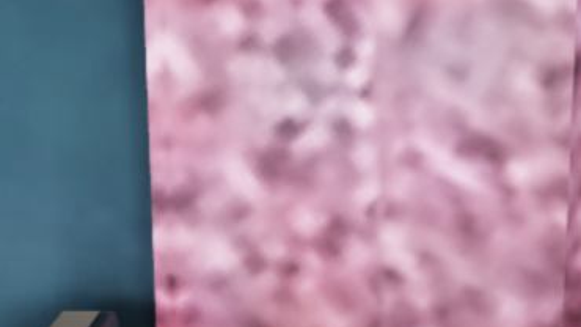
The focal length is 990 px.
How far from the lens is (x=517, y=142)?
0.132 m

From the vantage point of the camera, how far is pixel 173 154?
13.6cm

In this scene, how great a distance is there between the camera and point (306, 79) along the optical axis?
13.3cm

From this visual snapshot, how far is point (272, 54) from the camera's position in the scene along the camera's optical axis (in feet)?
0.435

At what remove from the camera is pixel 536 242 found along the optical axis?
0.441 ft

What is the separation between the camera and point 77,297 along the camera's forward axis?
143 mm

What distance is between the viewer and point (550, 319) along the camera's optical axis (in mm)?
136

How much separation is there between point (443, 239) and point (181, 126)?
0.039 metres

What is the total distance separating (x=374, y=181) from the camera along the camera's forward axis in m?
0.135

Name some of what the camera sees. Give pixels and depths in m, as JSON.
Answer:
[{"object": "playing card", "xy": [322, 172], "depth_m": 0.135}]

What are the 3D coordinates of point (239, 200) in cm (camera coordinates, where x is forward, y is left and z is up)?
(13.6, 0.7, -0.5)

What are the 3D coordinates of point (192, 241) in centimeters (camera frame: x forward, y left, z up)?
(13.8, 1.4, -1.1)

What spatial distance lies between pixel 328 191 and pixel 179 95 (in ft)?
0.079

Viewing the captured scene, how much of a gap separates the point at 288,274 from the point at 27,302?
3.8cm
